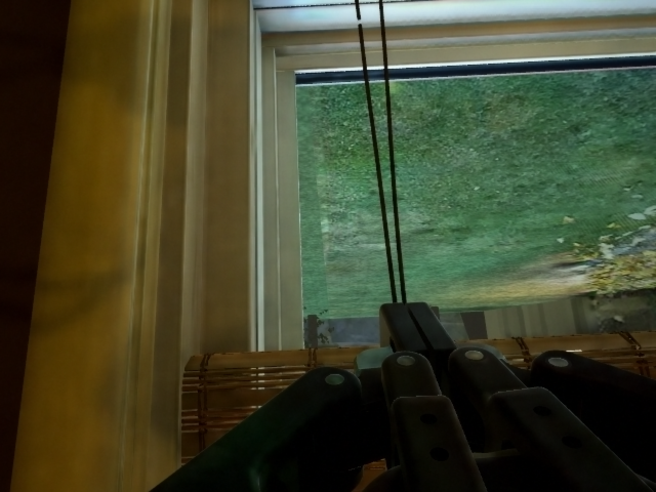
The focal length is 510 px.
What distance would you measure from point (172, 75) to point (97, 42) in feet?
0.136

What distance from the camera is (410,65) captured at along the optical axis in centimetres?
39.7

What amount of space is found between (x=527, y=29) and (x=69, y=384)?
38.5 centimetres

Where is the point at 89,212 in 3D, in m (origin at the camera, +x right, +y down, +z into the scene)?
(-0.109, -0.015, 0.232)

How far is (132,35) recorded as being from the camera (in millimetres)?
265

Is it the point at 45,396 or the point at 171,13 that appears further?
the point at 171,13

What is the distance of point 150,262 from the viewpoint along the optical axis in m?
0.243

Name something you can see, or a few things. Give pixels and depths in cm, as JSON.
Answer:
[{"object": "cord", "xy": [391, 136], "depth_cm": 19.2}]

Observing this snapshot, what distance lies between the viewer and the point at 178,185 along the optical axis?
0.267 m

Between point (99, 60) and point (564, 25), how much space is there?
33.2 cm

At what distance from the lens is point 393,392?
110 mm

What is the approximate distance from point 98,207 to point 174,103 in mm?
81

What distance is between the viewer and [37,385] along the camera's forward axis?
20.9 cm

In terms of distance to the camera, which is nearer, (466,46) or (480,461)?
(480,461)

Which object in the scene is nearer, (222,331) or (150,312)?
(150,312)

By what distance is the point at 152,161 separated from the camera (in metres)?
0.253

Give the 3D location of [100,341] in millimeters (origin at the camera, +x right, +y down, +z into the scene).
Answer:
(-97, 41, 217)

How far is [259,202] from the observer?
0.336 meters
